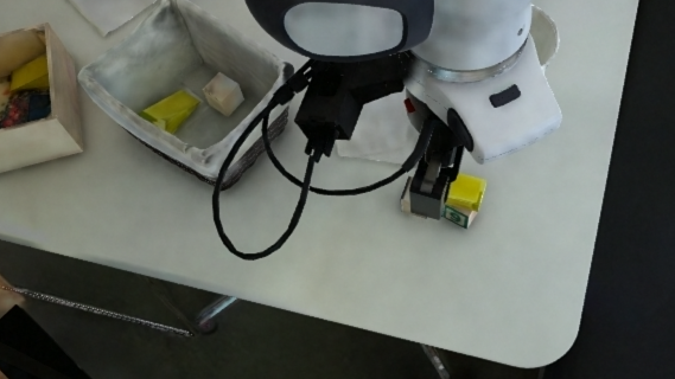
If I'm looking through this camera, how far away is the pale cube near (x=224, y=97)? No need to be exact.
about 30 inches

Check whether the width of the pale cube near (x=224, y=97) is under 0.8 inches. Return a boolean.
false

